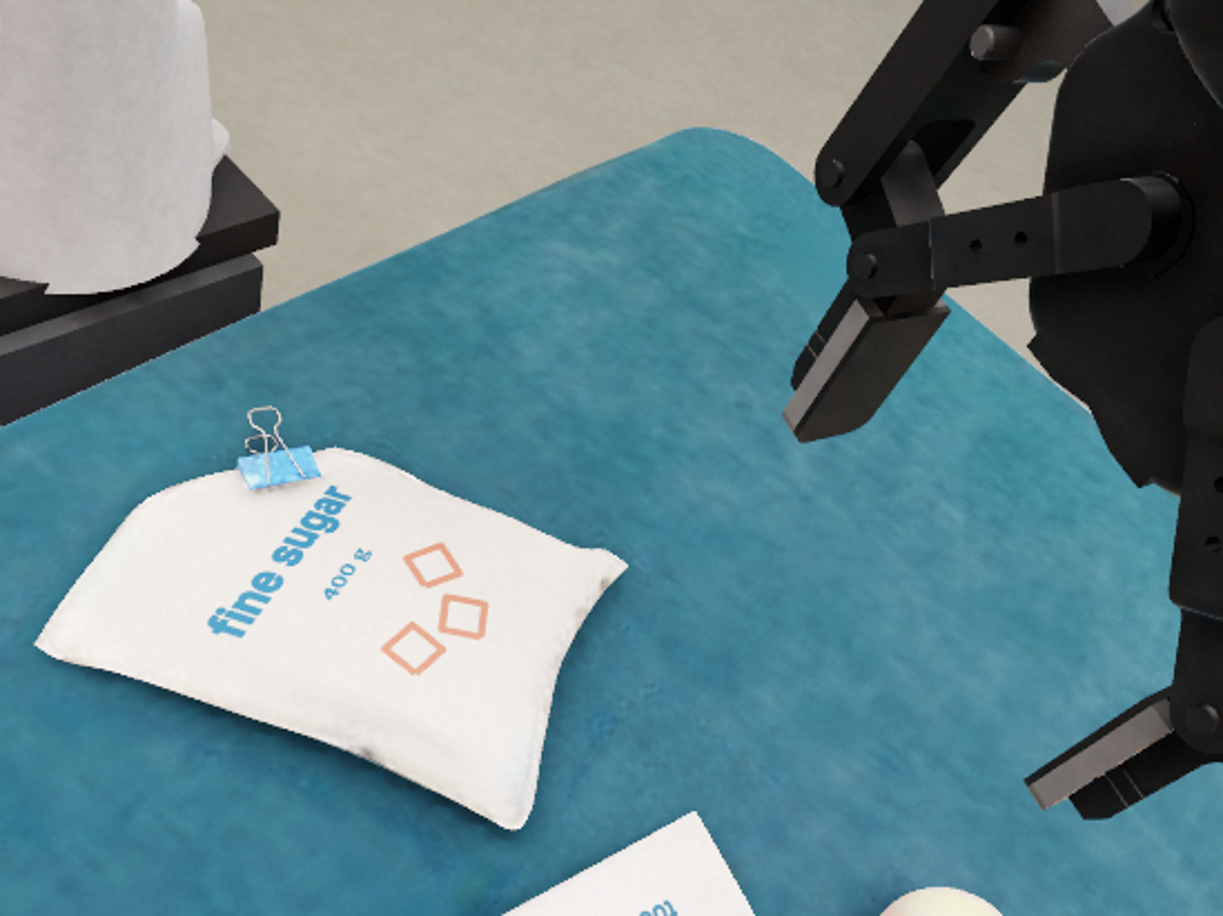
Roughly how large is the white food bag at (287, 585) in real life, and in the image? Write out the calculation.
Real size ≈ 19.0 cm
Edge pixels: (122, 523), (554, 686)
Size in the image = sqrt((554 - 122)^2 + (686 - 523)^2) = 462 px
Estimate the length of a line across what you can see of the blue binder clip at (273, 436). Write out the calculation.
Real size ≈ 3.6 cm
Edge pixels: (267, 405), (282, 483)
Size in the image = sqrt((282 - 267)^2 + (483 - 405)^2) = 79 px
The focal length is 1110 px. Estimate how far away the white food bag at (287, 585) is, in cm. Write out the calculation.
Depth = focal length * real size / size in the image = 1110 * 19.0 / 462 = 45.6 cm
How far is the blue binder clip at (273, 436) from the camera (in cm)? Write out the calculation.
Depth = focal length * real size / size in the image = 1110 * 3.6 / 79 = 50.6 cm
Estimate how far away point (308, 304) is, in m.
0.562
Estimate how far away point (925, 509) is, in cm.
63.9
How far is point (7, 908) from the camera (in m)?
0.375
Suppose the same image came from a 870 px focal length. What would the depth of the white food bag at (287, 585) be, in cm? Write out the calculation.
Depth = focal length * real size / size in the image = 870 * 19.0 / 462 = 35.8 cm
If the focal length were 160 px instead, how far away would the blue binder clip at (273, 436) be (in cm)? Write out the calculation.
Depth = focal length * real size / size in the image = 160 * 3.6 / 79 = 7.3 cm
